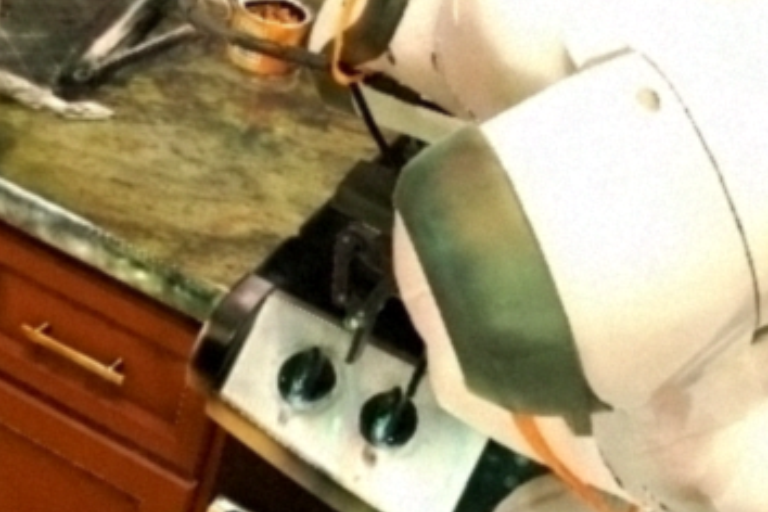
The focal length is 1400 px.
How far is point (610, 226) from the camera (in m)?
0.459
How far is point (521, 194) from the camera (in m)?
0.467
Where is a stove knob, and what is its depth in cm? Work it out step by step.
Position in the image: (378, 421)
Opposite edges: (362, 433), (416, 406)
Apparent span = √((416 - 362)² + (433 - 406)²) = 60 px
Physical span ≈ 4.8 cm
Distance from the camera = focal length × physical span / apparent span = 1400 × 4.8 / 60 = 112.0 cm
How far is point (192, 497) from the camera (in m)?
1.279
